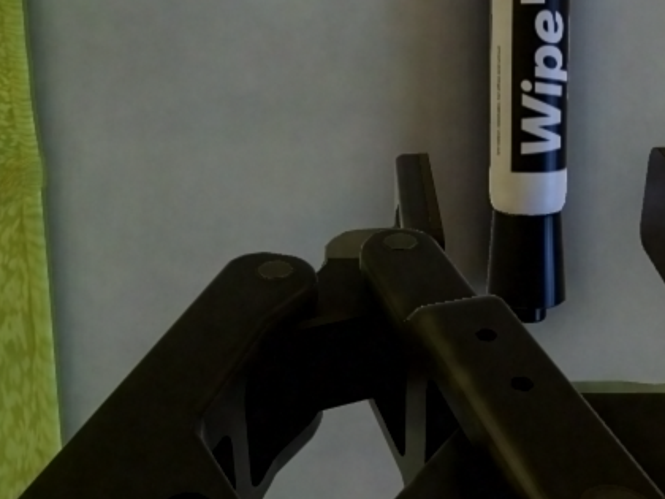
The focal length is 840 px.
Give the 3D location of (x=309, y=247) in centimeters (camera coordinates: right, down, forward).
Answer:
(-0.6, -0.1, 22.2)

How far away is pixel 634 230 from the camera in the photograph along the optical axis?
0.22 m

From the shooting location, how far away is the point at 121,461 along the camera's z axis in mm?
89

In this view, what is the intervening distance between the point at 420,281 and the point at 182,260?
0.397 ft

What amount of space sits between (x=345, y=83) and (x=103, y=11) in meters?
0.06

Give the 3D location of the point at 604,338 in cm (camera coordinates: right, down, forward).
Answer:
(7.2, 2.3, 22.6)

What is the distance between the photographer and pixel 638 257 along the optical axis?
8.65 inches

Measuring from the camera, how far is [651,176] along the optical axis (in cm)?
16.3

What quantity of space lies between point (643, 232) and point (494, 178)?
0.139 ft

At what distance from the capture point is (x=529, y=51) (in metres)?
0.19

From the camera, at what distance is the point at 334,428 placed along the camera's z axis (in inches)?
9.27

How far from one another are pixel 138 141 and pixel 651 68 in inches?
5.18

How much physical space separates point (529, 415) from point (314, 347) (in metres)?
0.04

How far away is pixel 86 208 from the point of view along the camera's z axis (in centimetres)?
22.1

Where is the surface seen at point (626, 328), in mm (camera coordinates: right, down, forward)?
(78, 21, 225)

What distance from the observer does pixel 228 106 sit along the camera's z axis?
0.21 m

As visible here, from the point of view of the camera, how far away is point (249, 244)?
0.22m
